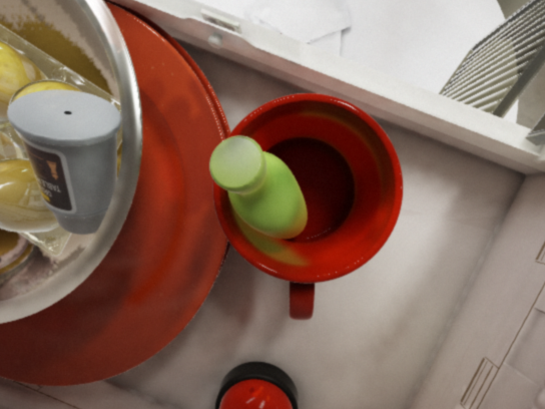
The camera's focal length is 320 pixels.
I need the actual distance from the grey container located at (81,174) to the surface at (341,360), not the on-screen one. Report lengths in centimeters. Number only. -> 21.9
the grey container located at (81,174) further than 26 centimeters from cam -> no
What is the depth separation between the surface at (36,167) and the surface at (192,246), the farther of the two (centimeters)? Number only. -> 6.2
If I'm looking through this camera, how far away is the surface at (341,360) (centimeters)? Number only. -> 24.2
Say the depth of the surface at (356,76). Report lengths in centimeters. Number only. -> 19.0
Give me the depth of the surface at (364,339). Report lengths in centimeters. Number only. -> 24.0
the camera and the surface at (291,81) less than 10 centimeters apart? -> no
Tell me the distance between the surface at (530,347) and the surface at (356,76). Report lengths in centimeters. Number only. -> 17.9
